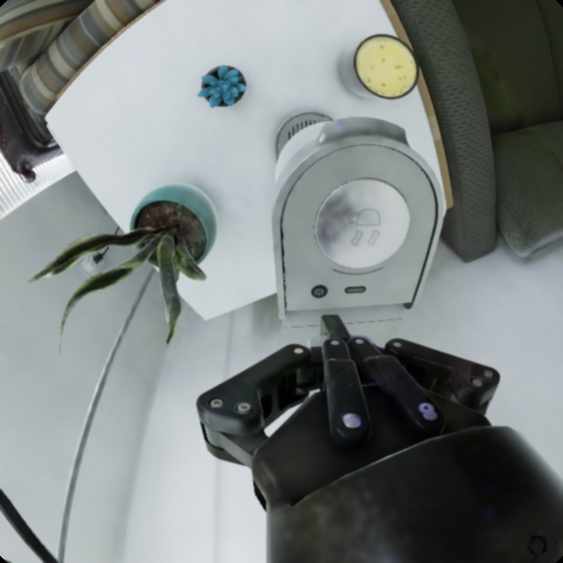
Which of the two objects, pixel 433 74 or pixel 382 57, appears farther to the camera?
pixel 433 74

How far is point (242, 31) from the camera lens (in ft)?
0.91

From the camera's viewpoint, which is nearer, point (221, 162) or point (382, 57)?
point (382, 57)

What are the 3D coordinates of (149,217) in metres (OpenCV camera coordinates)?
(-0.202, -0.097, 0.372)

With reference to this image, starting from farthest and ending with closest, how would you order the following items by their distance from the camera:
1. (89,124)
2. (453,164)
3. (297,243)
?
1. (453,164)
2. (89,124)
3. (297,243)

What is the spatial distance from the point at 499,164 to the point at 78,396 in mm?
1276

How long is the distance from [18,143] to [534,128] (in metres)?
1.55

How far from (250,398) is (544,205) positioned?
722 mm

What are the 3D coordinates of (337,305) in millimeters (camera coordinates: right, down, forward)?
(41, 18, 197)

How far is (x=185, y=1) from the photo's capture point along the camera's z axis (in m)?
0.23

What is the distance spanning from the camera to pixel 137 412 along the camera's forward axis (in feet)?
2.38

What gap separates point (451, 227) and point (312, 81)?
1.732 feet

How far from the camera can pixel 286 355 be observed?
0.12 metres

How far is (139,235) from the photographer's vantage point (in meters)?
0.35

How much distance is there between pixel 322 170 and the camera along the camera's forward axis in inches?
5.34

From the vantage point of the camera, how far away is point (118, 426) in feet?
2.07

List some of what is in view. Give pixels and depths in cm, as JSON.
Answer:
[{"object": "snake plant", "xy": [169, 244], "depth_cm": 31.0}, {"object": "grey machine", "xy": [330, 212], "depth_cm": 15.1}, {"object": "blue succulent", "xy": [219, 84], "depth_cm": 27.4}, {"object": "candle", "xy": [389, 61], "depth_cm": 23.8}]

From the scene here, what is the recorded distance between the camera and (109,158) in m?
0.39
